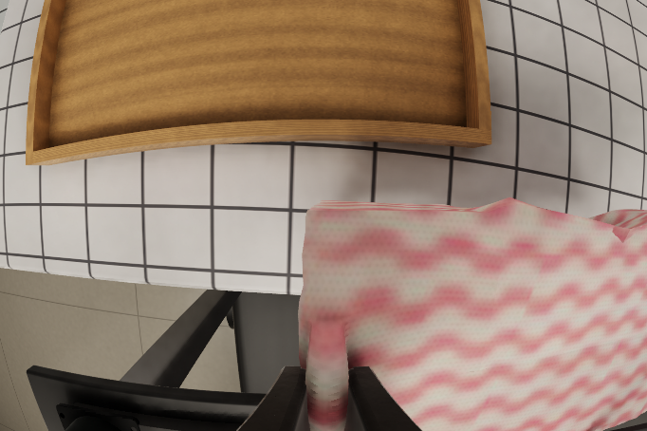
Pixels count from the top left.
Along where the gripper points, the separation between its tips and the wooden tray wall at (469, 2) is 11.5 centimeters.
Pointing the fingers straight at the wooden tray wall at (469, 2) calls for a shift of 8.6 centimeters to the right and 15.8 centimeters up.
